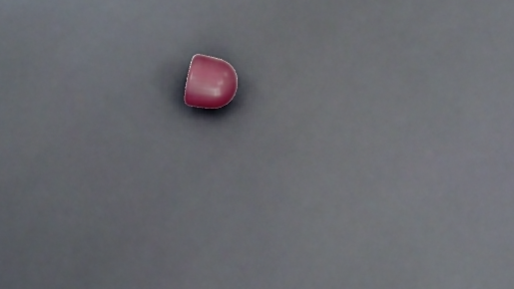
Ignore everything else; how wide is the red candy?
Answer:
12 millimetres.
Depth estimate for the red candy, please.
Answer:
119 millimetres.
